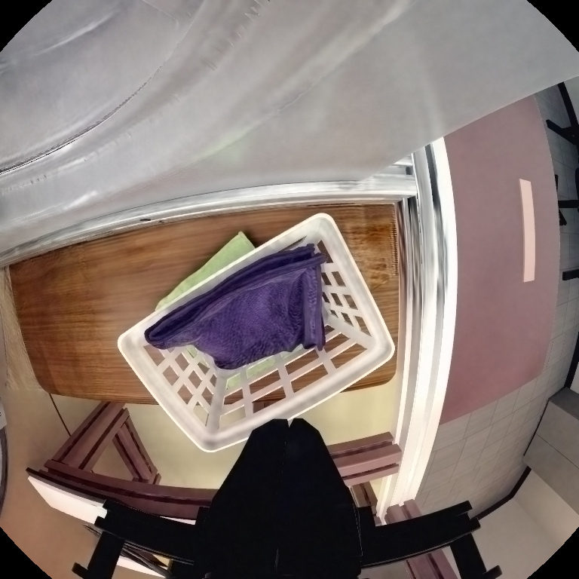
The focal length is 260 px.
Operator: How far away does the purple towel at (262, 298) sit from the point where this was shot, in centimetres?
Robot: 17.4
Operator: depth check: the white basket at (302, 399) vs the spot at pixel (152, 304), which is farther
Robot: spot at pixel (152, 304)
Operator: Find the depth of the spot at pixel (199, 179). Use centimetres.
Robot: 12.1
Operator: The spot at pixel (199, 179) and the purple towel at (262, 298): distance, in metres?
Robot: 0.087
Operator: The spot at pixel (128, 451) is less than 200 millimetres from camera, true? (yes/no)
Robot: No.
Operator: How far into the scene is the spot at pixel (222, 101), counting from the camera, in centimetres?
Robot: 6.4
